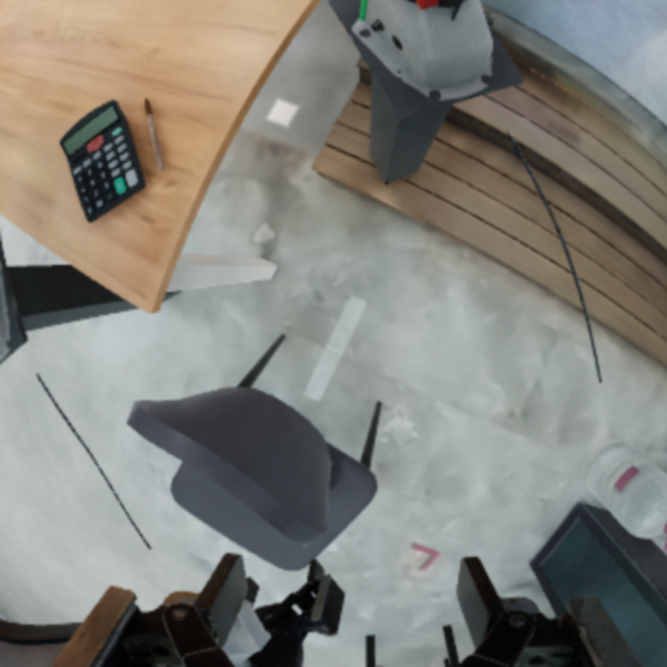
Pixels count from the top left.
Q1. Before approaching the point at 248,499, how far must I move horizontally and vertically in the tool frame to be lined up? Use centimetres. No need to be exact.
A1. Left: 14 centimetres; down: 12 centimetres

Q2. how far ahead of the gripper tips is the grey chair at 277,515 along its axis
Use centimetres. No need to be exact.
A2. Approx. 28 centimetres

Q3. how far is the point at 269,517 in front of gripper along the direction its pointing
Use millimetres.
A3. Approx. 280 millimetres

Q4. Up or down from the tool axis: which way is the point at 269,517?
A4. Down

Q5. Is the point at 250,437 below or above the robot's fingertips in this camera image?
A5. Above

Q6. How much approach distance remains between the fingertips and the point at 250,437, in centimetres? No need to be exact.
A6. Approx. 38 centimetres

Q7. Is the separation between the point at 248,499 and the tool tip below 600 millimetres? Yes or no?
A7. Yes

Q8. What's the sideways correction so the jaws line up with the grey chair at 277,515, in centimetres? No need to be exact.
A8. Left: 10 centimetres

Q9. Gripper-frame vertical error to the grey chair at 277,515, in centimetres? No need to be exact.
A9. Down: 14 centimetres

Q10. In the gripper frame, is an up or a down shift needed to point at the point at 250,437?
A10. Down

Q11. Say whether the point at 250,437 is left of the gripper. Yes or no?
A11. Yes

